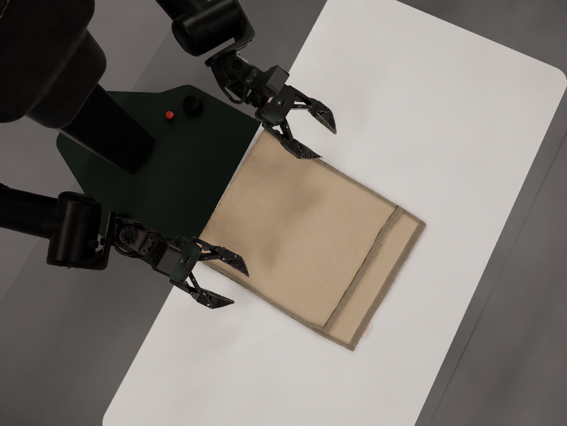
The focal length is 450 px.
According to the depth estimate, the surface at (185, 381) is 984 mm from the camera.
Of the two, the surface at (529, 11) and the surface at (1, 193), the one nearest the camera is the surface at (1, 193).
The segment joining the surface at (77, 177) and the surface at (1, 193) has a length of 772 mm.
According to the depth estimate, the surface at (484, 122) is 1040 mm from the camera.
